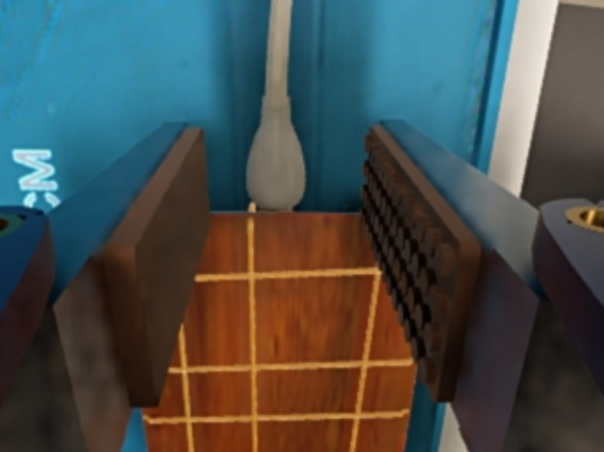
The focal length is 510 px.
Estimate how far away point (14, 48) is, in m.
0.11
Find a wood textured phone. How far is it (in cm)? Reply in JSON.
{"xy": [344, 305], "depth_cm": 13.0}
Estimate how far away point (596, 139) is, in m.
0.57
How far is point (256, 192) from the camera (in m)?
0.12
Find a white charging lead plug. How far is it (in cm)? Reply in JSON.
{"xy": [284, 162], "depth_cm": 11.4}
